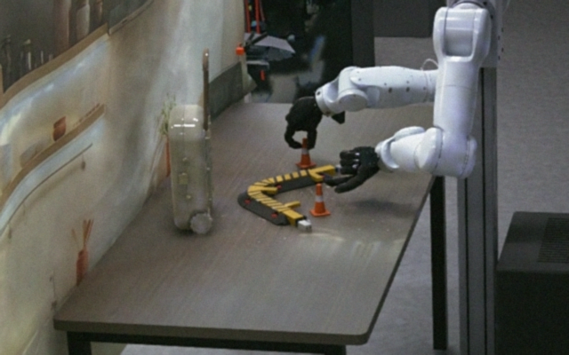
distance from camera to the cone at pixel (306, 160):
482 cm
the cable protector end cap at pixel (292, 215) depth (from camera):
445 cm
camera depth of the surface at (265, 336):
387 cm
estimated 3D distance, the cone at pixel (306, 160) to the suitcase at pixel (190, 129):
56 cm
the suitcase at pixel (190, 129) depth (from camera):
433 cm
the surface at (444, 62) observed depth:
409 cm
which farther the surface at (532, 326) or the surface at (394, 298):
the surface at (394, 298)
